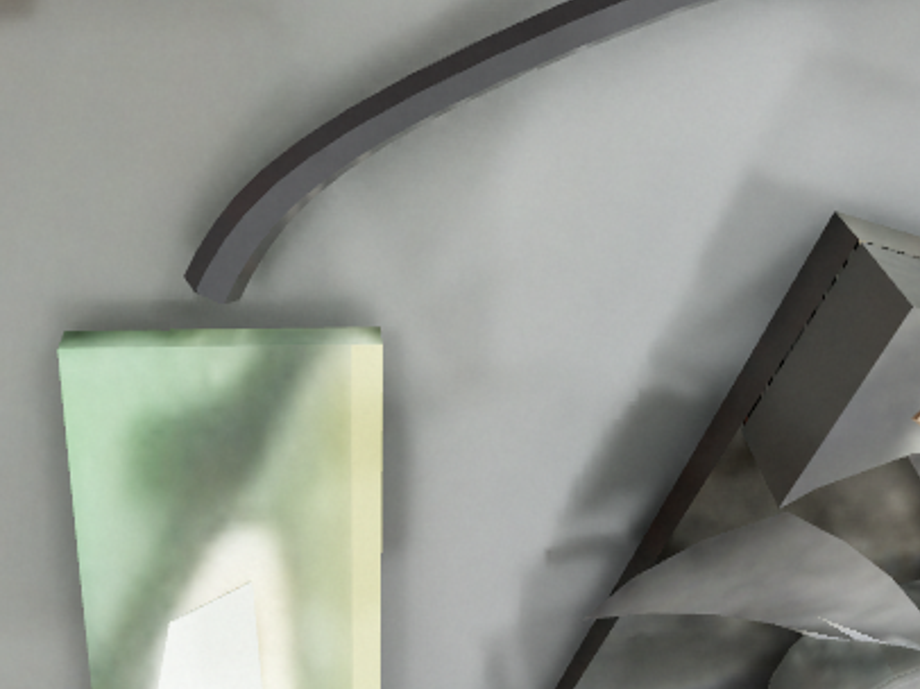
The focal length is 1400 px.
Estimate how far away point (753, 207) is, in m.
0.134
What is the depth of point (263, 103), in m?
0.125
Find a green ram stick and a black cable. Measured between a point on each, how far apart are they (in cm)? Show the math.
Green ram stick: at (279, 588), depth: about 14.2 cm
Black cable: at (628, 12), depth: about 11.5 cm
Offset across the image: about 6.2 cm
Depth offset = 14.2 - 11.5 = 2.7 cm
Distance = sqrt(offset across the image^2 + depth offset^2) = sqrt(6.2^2 + 2.7^2) = 6.8 cm
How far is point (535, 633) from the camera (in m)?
0.153
